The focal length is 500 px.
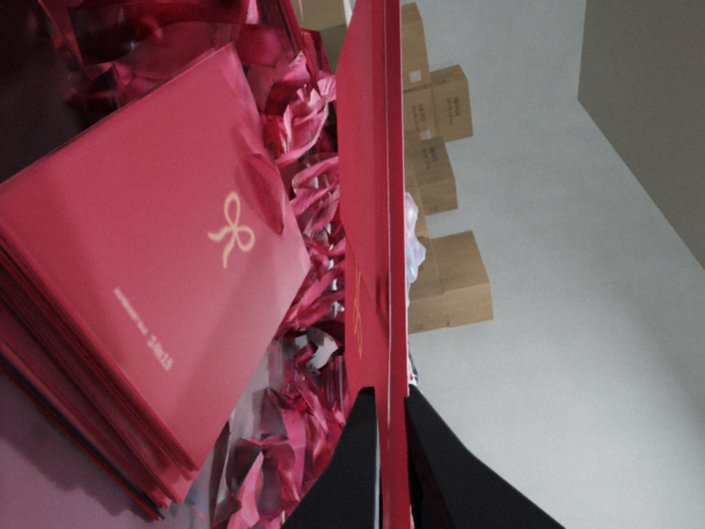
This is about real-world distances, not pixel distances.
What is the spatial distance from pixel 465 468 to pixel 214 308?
175 mm

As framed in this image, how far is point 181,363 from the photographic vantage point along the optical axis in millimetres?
208

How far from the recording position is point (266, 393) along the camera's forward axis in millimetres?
400

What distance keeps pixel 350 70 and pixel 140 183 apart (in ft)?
0.32

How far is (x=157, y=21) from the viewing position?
0.26 m

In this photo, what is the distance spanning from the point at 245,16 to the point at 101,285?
0.606ft

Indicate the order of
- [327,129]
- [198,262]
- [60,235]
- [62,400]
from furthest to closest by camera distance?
[327,129] → [198,262] → [62,400] → [60,235]

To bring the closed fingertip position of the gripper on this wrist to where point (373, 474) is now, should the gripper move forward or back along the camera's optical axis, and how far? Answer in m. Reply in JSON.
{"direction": "back", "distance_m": 0.042}

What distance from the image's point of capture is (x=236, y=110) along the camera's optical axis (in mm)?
251

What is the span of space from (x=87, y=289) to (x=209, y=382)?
7.8 cm

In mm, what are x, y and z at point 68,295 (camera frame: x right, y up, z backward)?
(-92, -10, -161)

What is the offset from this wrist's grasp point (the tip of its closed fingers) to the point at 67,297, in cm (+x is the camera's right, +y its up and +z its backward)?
(-10.0, 2.3, -4.3)

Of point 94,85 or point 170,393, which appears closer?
point 170,393

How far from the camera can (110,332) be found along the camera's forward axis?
175 mm

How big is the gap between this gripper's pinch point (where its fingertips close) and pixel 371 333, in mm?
20

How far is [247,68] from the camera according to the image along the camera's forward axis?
1.018 feet

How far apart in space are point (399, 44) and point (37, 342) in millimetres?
158

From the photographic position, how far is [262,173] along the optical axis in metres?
0.26

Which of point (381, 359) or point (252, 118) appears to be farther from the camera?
point (252, 118)

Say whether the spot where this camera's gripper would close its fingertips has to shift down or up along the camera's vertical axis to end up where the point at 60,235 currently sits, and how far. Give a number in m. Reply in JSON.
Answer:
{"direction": "up", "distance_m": 0.042}

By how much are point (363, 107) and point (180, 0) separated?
0.669 feet

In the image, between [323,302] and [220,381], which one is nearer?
[220,381]

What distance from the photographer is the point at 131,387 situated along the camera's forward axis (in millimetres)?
184

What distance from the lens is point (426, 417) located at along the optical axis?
94 millimetres

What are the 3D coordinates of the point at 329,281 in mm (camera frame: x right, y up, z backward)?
(-22, -16, -475)

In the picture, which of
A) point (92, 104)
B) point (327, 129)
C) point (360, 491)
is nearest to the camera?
point (360, 491)

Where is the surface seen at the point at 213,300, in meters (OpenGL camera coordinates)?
(-0.064, -0.017, -0.229)
